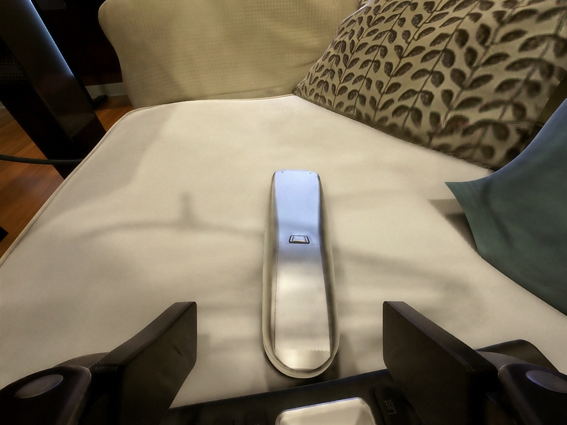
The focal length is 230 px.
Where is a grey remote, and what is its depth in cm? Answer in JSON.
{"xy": [307, 334], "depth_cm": 10.1}
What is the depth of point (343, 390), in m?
0.084
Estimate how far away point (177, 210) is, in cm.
19.8
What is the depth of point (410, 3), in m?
0.303
